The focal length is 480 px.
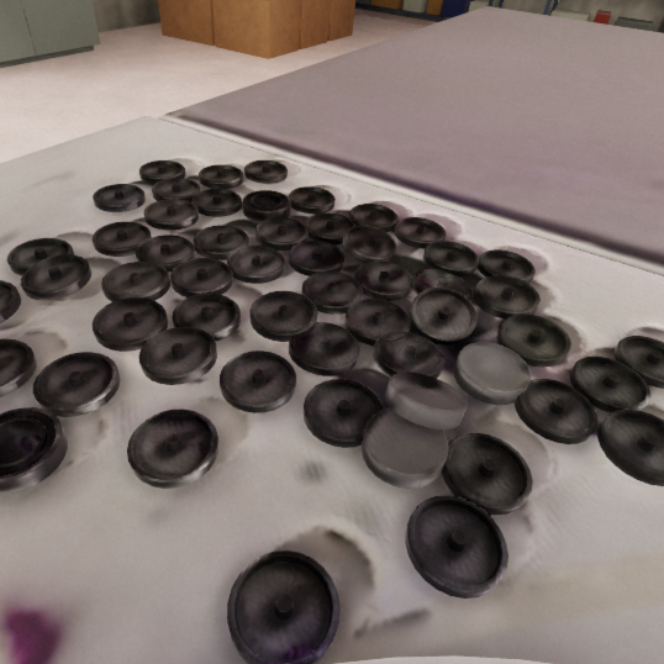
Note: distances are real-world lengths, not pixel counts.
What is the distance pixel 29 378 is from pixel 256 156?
28.0 centimetres

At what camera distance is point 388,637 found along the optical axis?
0.146 m

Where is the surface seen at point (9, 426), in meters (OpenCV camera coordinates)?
(-0.125, 0.037, 0.179)

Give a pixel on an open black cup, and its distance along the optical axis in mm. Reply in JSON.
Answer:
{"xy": [36, 451], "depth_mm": 171}

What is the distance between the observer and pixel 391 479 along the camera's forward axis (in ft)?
0.601

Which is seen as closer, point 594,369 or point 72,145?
point 594,369

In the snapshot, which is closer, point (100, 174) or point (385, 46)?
point (100, 174)

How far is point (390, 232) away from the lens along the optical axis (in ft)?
1.100

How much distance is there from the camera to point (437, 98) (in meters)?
0.608

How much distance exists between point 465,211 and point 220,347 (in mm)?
237

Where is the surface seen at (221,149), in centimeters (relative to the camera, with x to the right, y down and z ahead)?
(-9.7, -15.9, 41.9)

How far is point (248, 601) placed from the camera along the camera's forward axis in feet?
0.480

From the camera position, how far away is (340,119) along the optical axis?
0.519m

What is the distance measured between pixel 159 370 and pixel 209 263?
0.308 feet

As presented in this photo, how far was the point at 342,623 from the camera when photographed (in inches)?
5.80

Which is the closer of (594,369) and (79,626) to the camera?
(79,626)

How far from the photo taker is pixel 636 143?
0.536 meters

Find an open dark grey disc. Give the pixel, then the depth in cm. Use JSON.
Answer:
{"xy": [436, 312], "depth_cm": 25.9}

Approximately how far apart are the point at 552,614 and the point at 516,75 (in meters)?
0.765
